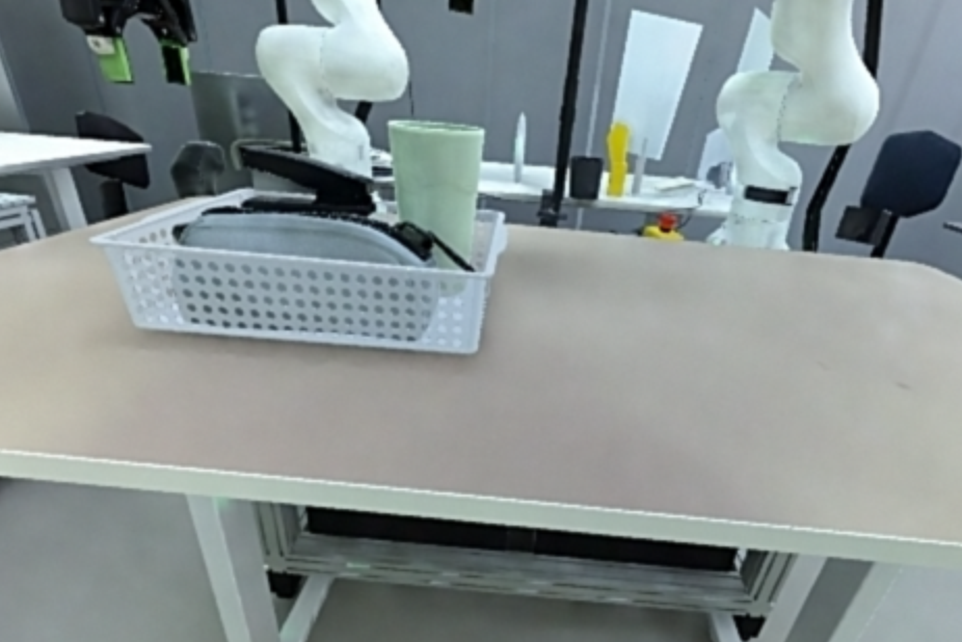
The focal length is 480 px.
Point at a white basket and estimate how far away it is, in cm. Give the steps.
Pixel: (451, 323)
Endpoints: (106, 252), (490, 282)
Span in pixels = sqrt((490 - 106)^2 + (282 - 252)^2) = 385 px
Actual span: about 27.8 cm
Depth = focal length * actual span / span in pixels = 480 * 27.8 / 385 = 34.7 cm
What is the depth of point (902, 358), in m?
0.454
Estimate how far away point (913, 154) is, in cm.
143.9
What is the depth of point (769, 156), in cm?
86.6
